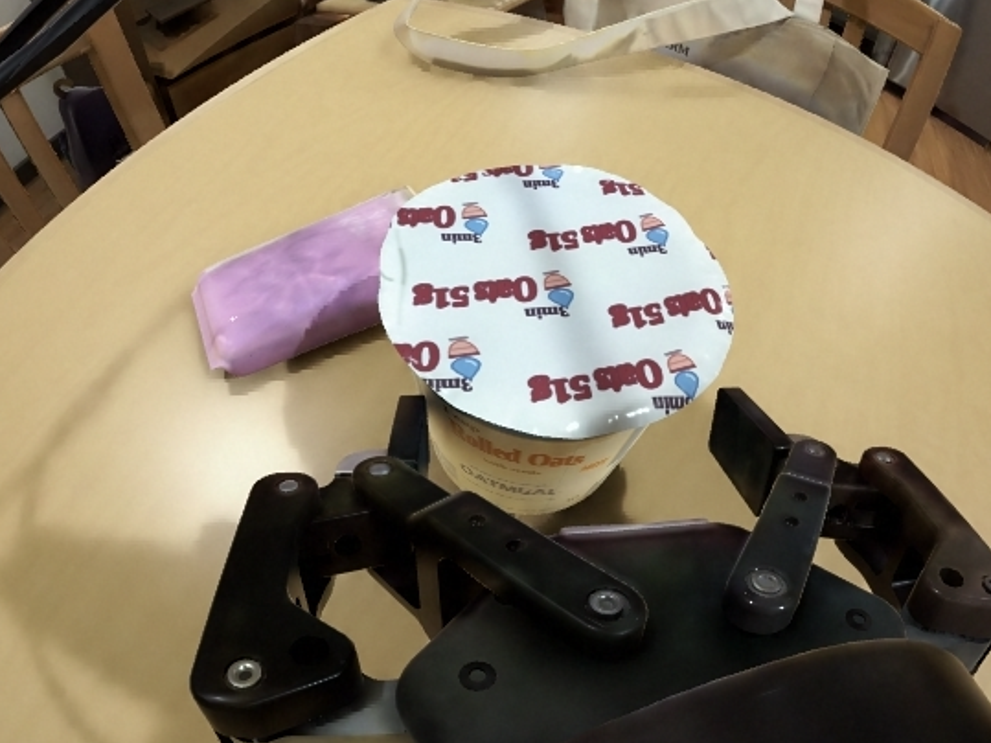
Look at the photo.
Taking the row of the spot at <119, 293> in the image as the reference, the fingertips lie below it.
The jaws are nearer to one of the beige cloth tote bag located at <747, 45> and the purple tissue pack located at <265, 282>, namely the purple tissue pack.
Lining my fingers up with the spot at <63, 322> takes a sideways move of 24.5 centimeters left.
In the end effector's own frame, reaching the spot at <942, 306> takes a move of 25.8 centimeters right, 1.5 centimeters up and 9.3 centimeters forward.
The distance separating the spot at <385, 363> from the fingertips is 8.8 centimeters.
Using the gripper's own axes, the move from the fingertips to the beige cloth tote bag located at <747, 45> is 21.9 centimeters right, 19.2 centimeters up and 32.0 centimeters forward.
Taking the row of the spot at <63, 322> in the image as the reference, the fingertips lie below it.
